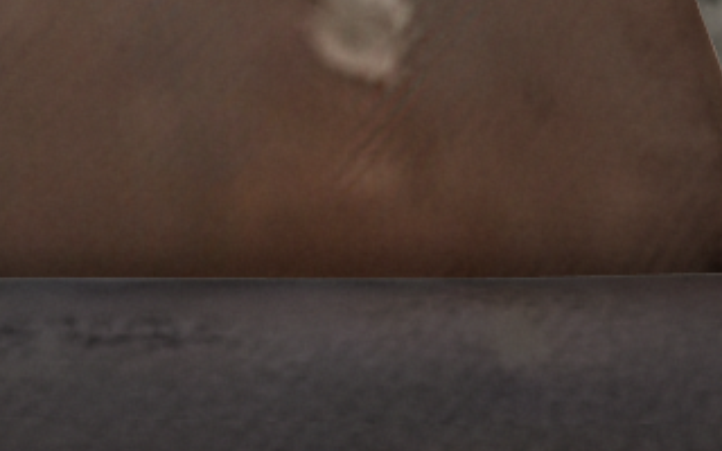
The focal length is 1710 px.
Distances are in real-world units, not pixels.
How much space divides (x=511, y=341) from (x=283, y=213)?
0.032 metres

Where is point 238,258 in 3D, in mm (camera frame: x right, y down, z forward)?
(-14, 4, 193)

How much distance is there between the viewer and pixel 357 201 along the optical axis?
0.643ft

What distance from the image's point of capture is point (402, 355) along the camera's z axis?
0.176 m

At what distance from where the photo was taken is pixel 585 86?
0.203 meters

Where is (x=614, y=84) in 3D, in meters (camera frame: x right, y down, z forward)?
(0.030, -0.017, 0.204)

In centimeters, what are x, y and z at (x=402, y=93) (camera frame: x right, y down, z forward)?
(0.5, -1.5, 19.7)

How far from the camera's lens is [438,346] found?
0.177 meters

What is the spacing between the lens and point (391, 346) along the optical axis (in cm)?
17.6

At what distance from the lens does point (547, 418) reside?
17.8 cm

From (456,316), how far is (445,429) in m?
0.012

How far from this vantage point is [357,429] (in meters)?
0.175

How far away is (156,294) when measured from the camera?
17.6 centimetres

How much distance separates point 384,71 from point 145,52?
0.091ft

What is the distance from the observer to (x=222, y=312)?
175 millimetres

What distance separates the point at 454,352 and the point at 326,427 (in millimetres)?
15

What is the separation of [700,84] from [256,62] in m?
0.055
